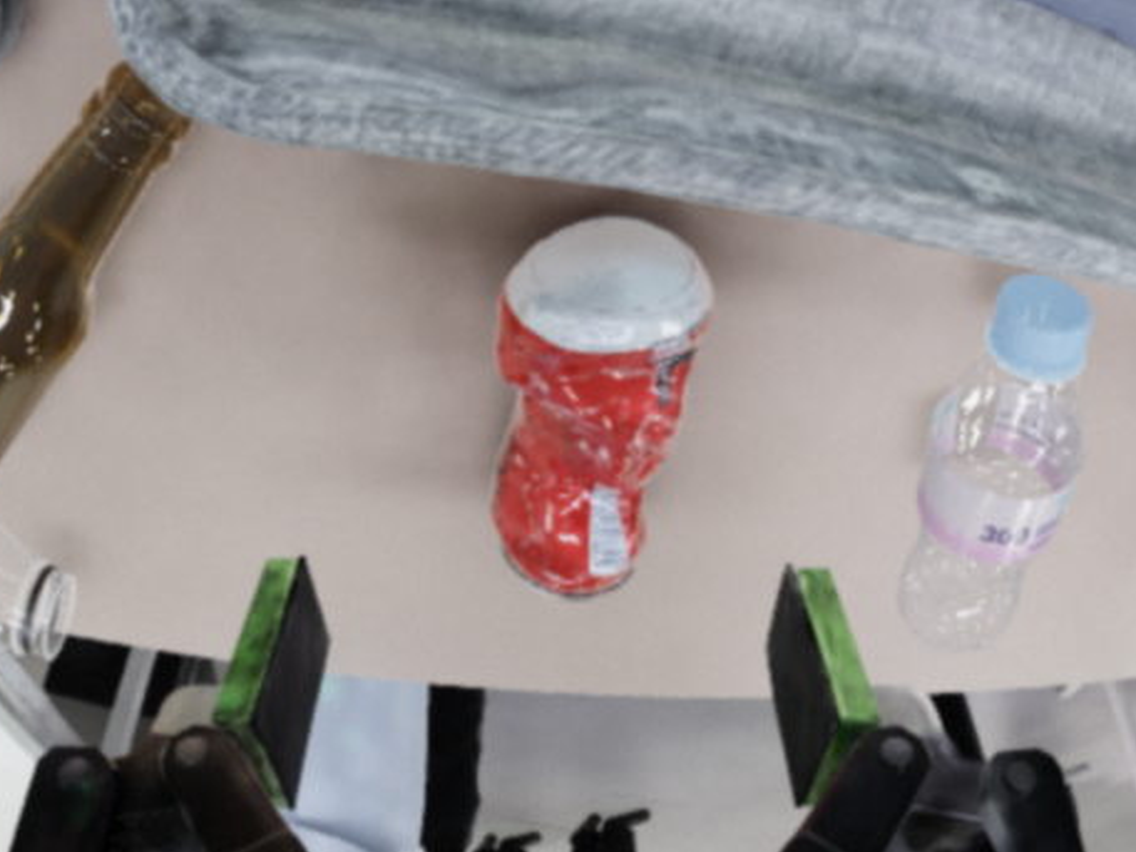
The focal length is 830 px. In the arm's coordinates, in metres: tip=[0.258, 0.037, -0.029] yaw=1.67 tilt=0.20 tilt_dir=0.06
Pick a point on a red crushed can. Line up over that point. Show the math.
Red crushed can: at (620, 284)
Going straight down, the gripper lands at: (551, 355)
Gap right in the image ≈ 0.017 m
Gap up in the image ≈ 0.015 m
Image right, in the arm's axes = (cos(yaw), sin(yaw)) = (cos(1.67), sin(1.67)) = (-0.099, 0.995)
Image up, in the arm's axes = (-sin(yaw), cos(yaw)) = (-0.995, -0.099)
Move = gap right * image right + gap up * image up = 0.017 * (-0.099, 0.995) + 0.015 * (-0.995, -0.099) = (-0.017, 0.015) m
New position = tip + move = (0.258, 0.037) + (-0.017, 0.015) = (0.241, 0.052) m
Length of the move = sqrt((-0.017)^2 + 0.015^2) = 0.023 m
Lined up before moving (within 0.02 m)? 0.023 >= 0.02, so no
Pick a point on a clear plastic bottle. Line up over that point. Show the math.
Clear plastic bottle: at (948, 599)
Going straight down, the gripper lands at: (551, 355)
Gap right in the image ≈ 0.152 m
Gap up in the image ≈ -0.124 m
Image right, in the arm's axes = (cos(yaw), sin(yaw)) = (cos(1.67), sin(1.67)) = (-0.099, 0.995)
Image up, in the arm's axes = (-sin(yaw), cos(yaw)) = (-0.995, -0.099)
Move = gap right * image right + gap up * image up = 0.152 * (-0.099, 0.995) + (-0.124) * (-0.995, -0.099) = (0.108, 0.164) m
New position = tip + move = (0.258, 0.037) + (0.108, 0.164) = (0.366, 0.201) m
Length of the move = sqrt(0.108^2 + 0.164^2) = 0.196 m
Lined up before moving (within 0.02 m)? 0.196 >= 0.02, so no
